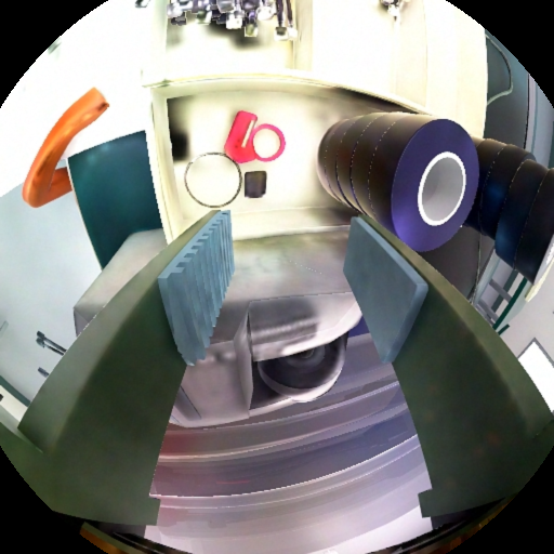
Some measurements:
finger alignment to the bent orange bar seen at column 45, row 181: left 0.179 meters, up 0.045 meters
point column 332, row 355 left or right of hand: right
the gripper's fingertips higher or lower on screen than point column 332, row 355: higher
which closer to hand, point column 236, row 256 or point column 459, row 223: point column 236, row 256
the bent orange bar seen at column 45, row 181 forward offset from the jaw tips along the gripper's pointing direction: 0.038 meters
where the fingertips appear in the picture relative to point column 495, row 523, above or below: above
